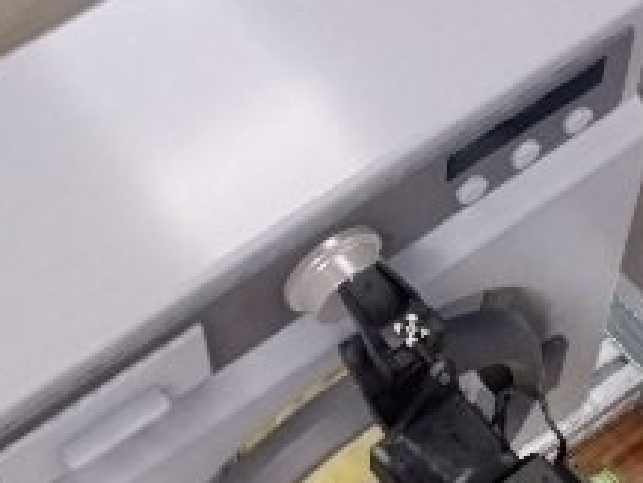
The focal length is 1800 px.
<question>Please report the distance between the lens and point (40, 197).
1) 0.759 m 2) 0.532 m 3) 0.373 m 4) 1.083 m</question>
<answer>1</answer>
<question>Would you say the washing machine soap drawer at pixel (31, 466) sits under 2 m away from the camera?
1) No 2) Yes</question>
<answer>2</answer>
<question>Can you tell me which is farther away, point (205, 277) or point (623, 451)?
1) point (623, 451) 2) point (205, 277)</question>
<answer>1</answer>
<question>Distance of point (131, 395) from the lens?
1) 0.767 m 2) 0.464 m 3) 1.268 m 4) 2.095 m</question>
<answer>1</answer>
<question>how far is it the washing machine soap drawer at pixel (31, 466) to point (40, 197)
1) 0.038 m 2) 0.065 m 3) 0.111 m</question>
<answer>3</answer>
<question>what depth is point (81, 96) at
1) 1.274 m 2) 2.076 m 3) 0.782 m 4) 3.383 m</question>
<answer>3</answer>
